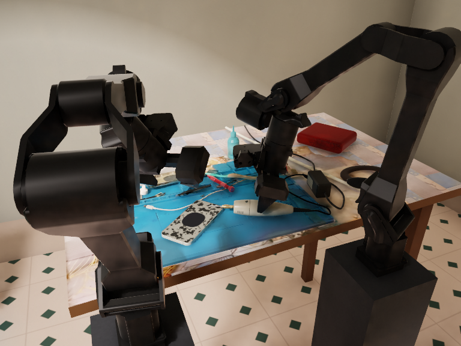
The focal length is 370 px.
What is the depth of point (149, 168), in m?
0.60
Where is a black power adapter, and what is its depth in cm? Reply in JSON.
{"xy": [318, 184], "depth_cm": 87.4}
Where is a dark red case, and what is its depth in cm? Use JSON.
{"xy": [330, 135], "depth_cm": 113.6}
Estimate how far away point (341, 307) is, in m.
0.71
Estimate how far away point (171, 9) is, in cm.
194.6
